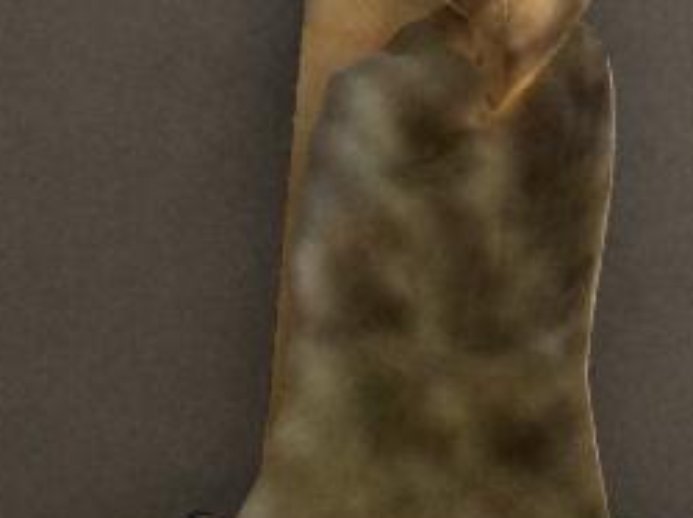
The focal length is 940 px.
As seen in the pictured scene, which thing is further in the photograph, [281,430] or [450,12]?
[450,12]

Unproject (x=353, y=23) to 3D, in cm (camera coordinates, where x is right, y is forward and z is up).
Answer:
(0.1, 12.8, 3.1)

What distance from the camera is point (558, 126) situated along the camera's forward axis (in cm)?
10.0

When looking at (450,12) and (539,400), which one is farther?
(450,12)

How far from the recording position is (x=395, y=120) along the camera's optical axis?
10.4 centimetres

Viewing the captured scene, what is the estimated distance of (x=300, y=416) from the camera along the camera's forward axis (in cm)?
8.7

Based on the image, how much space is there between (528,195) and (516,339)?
0.018 m

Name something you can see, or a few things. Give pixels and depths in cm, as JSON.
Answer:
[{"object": "olive-brown block", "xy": [406, 452], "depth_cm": 8.5}]

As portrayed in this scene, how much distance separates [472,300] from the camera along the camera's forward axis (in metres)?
0.092

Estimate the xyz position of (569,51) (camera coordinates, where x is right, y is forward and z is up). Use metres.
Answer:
(0.025, 0.104, 0.023)

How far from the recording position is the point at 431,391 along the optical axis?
0.085 meters

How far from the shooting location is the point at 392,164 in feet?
0.331

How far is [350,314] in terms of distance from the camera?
0.093 m

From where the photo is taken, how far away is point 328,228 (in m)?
0.097

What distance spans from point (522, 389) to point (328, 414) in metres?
0.018
